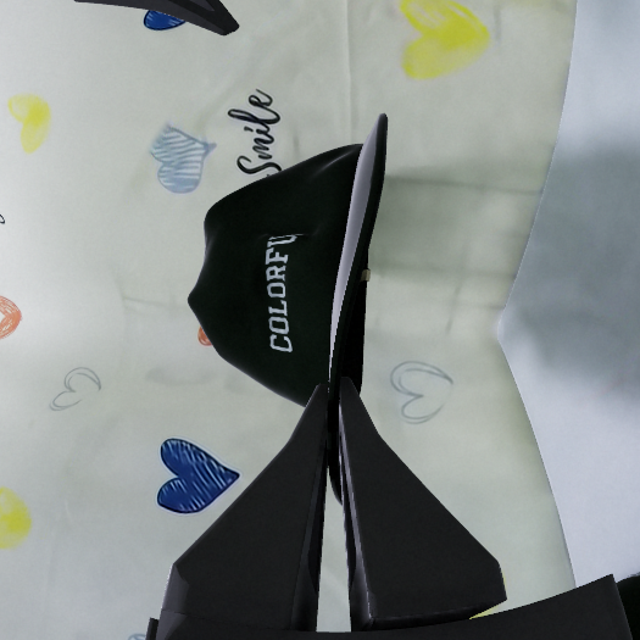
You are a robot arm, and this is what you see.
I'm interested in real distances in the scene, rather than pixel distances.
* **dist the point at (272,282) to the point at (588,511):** 30 cm
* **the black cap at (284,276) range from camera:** 19 cm
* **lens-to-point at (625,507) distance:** 16 cm
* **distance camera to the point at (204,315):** 23 cm
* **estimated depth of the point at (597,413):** 21 cm
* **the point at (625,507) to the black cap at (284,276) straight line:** 28 cm
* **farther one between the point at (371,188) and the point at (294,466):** the point at (371,188)
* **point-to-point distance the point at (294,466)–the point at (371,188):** 7 cm
